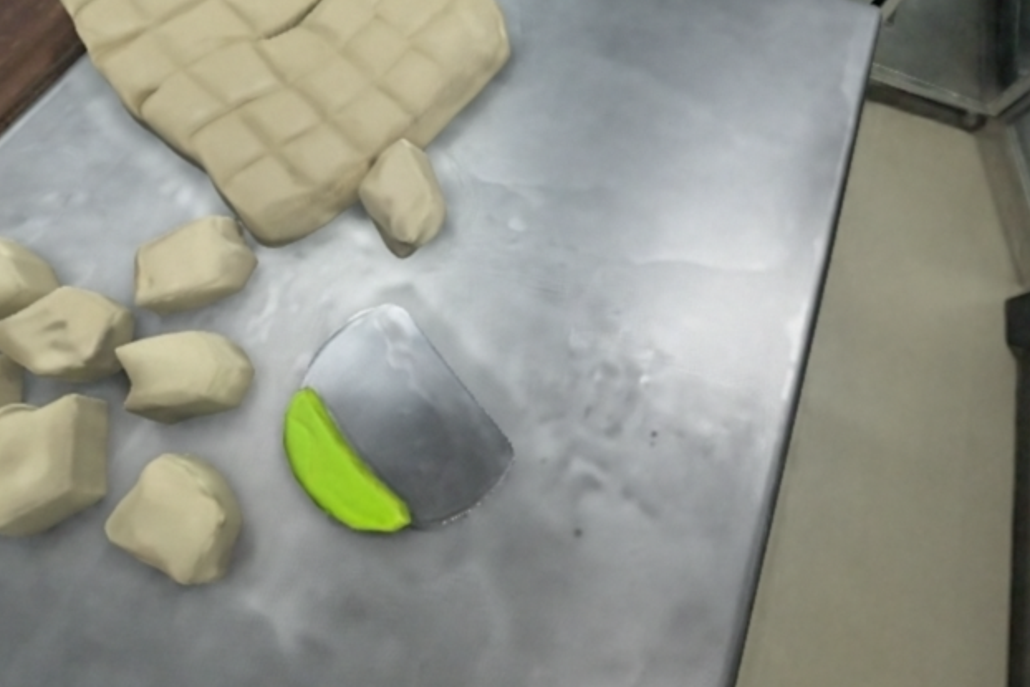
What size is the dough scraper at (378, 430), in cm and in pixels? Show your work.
Real size ~ 15.1 cm
Endpoints: (316, 352), (450, 519)
Apparent size = sqrt((450 - 316)**2 + (519 - 352)**2) = 214 px
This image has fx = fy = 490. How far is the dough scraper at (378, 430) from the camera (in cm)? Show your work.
Distance = focal length * real size / apparent size = 490 * 15.1 / 214 = 34.6 cm
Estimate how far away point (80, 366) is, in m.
0.310
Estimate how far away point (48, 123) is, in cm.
40.5
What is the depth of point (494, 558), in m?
0.323
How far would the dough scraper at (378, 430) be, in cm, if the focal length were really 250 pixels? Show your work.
Distance = focal length * real size / apparent size = 250 * 15.1 / 214 = 17.6 cm
